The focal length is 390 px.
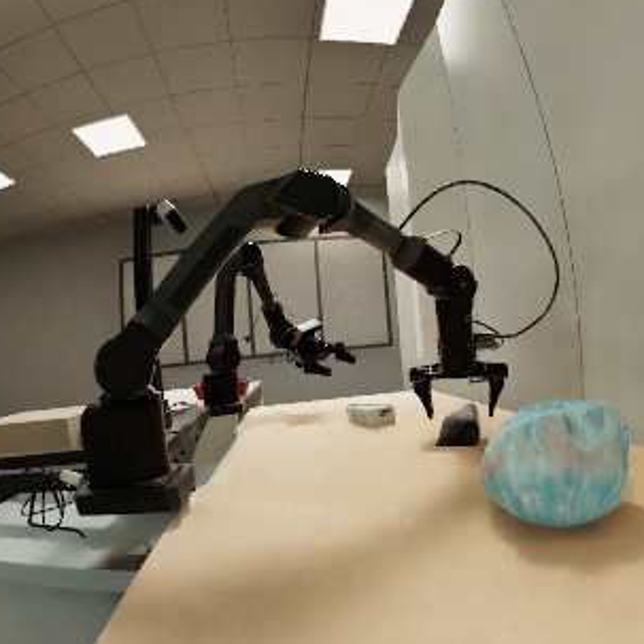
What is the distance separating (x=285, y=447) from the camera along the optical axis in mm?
660

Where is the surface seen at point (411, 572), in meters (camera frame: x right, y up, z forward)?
(0.059, -0.175, 0.228)

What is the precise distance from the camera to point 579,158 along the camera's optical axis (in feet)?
1.64

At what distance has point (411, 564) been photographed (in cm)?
23.9

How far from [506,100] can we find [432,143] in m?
0.50

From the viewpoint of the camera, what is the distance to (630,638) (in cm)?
10.3

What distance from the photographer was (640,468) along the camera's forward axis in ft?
1.03

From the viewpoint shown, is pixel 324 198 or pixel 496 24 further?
pixel 496 24

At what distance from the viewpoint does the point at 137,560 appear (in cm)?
44.2

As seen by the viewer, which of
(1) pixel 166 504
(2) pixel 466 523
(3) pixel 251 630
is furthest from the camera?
(1) pixel 166 504

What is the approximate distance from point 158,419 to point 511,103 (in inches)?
33.05

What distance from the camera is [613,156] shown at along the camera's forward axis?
427 mm

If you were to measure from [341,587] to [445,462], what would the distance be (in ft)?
0.97

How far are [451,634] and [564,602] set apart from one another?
0.07 meters

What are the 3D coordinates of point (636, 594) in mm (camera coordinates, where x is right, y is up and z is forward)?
(185, -158, 134)

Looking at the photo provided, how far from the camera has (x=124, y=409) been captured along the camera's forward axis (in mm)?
352

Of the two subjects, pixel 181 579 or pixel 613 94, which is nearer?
pixel 181 579
